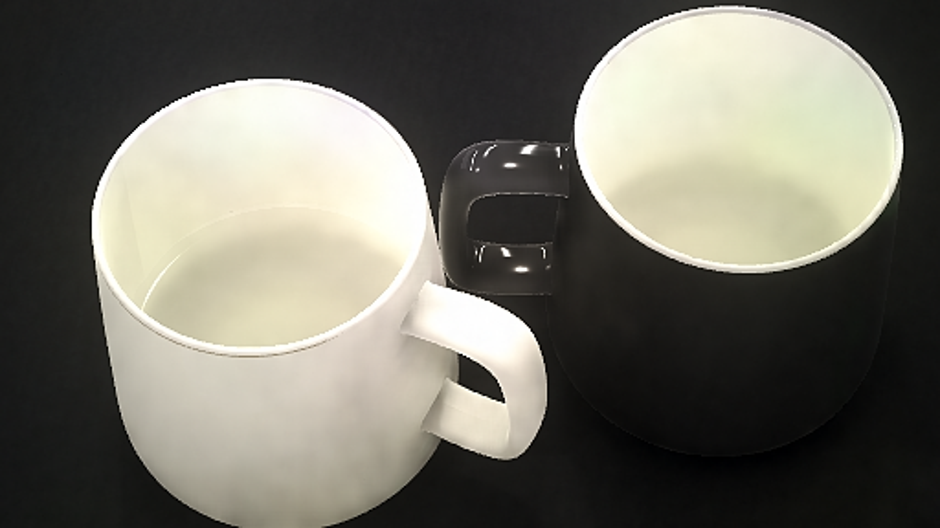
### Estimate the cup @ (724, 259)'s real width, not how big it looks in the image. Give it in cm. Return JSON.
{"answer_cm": 10.7}

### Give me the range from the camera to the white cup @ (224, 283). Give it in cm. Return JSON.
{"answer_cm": 56.8}

